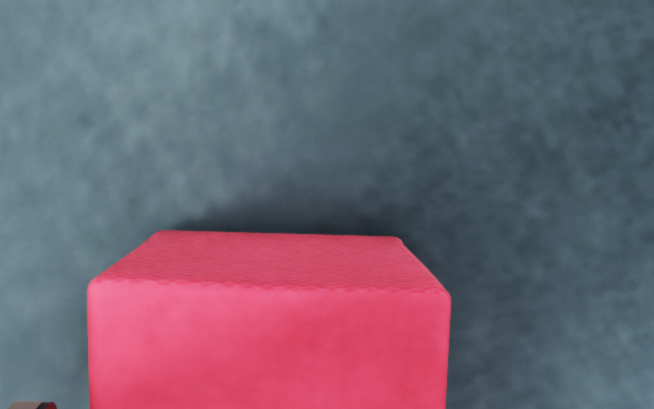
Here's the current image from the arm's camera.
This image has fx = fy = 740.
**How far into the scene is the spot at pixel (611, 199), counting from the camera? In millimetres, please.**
214 mm

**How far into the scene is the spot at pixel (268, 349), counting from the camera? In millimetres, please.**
141 mm

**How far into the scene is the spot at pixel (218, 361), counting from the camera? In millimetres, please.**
141 mm

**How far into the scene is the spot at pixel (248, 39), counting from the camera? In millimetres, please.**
204 mm

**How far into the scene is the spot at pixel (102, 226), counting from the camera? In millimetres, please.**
208 mm

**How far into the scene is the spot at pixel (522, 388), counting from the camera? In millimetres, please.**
219 mm

